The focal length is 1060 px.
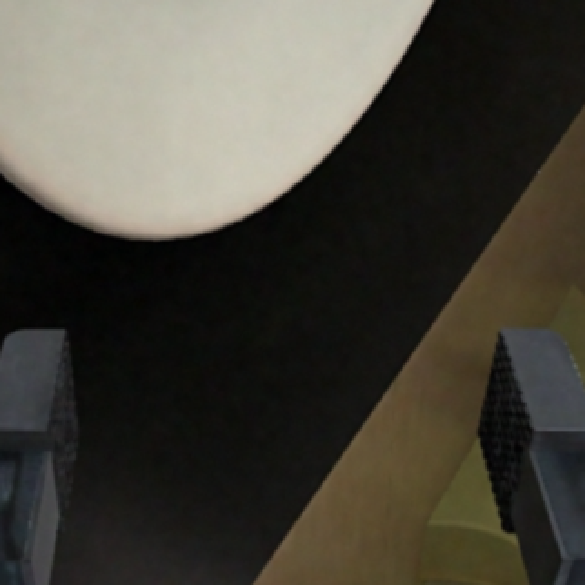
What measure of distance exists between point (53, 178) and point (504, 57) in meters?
0.25

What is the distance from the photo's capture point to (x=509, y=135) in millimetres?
395

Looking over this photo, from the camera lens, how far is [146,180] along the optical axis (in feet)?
0.52

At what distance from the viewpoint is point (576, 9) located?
0.41m

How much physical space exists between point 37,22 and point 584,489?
0.09 m

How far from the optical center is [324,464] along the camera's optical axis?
34.3cm

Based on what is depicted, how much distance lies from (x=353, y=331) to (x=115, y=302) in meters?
0.13

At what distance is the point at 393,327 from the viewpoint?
35.6cm

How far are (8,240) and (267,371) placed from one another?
0.12 m

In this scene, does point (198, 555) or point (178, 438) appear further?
point (198, 555)

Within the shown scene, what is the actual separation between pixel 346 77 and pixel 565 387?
98 mm

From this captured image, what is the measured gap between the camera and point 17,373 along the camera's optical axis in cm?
12.4

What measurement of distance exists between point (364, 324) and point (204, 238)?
117 millimetres

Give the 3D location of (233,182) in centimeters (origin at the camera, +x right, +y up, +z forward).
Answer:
(-1.0, 1.8, 18.0)

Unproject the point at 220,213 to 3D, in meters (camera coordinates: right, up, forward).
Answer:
(-0.012, 0.013, 0.175)

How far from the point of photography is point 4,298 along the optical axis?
169 millimetres

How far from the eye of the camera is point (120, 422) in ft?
0.71

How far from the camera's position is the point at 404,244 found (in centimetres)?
33.5

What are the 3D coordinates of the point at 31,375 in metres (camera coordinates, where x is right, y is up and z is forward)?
(-0.031, -0.010, 0.124)
